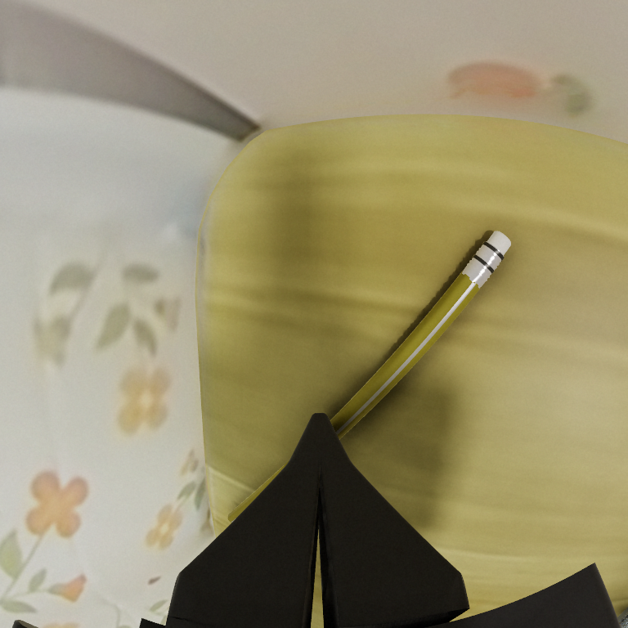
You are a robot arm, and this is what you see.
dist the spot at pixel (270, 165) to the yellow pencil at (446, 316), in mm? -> 87 mm
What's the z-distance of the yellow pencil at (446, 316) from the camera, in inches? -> 3.3 in
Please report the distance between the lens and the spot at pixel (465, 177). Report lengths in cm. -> 8.3 cm
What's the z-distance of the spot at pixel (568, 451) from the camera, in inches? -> 2.9 in
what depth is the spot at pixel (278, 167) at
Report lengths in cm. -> 11.1 cm
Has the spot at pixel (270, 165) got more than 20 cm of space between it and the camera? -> no
